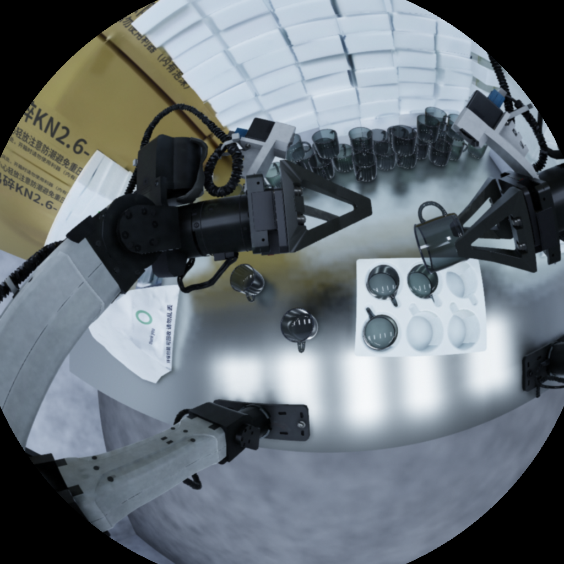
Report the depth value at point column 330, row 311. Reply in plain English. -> Approximately 14.2 inches.
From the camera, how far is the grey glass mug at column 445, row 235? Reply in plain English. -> Roughly 5.8 inches.
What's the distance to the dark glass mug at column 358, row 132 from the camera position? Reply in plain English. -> 14.7 inches or so.
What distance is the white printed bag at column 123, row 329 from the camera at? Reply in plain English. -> I'd estimate 17.6 inches.
